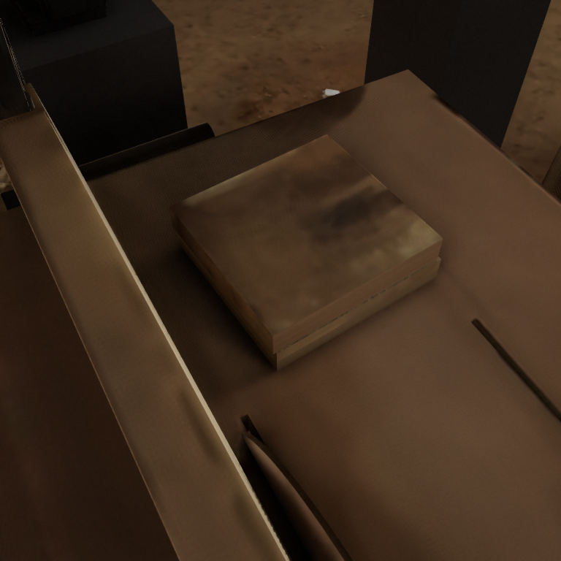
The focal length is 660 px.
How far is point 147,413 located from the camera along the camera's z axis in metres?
0.221

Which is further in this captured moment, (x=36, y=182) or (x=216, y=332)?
(x=216, y=332)

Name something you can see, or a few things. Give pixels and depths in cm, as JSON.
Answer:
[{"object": "table saw blade", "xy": [284, 483], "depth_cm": 25.8}, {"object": "wooden square block", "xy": [274, 223], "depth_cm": 34.0}, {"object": "wooden fence strip", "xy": [195, 517], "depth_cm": 19.9}]

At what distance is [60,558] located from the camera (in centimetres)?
27.0

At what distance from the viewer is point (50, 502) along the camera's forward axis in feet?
0.932

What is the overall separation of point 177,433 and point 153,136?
0.416 m

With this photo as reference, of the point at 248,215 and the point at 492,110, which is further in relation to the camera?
the point at 492,110

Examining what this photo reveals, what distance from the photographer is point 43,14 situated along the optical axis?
502mm

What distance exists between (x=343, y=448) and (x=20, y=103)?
24.9 cm

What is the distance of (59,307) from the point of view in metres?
0.347

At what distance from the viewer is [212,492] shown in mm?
204

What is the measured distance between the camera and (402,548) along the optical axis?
27.3 centimetres

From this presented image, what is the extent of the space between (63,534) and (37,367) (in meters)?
0.085

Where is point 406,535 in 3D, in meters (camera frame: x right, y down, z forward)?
(0.053, 0.106, 0.276)

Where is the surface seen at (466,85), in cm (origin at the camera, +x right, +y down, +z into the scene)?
(21.7, -22.8, 77.0)

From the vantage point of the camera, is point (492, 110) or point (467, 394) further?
point (492, 110)

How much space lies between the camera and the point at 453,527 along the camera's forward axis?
0.912 ft

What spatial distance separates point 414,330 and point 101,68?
33.0cm
